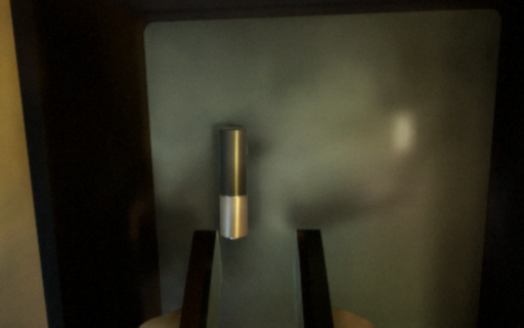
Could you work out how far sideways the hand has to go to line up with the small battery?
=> 0.8 cm to the left.
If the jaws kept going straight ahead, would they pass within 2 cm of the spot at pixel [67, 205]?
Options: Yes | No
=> No
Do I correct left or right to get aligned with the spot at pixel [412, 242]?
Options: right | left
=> right
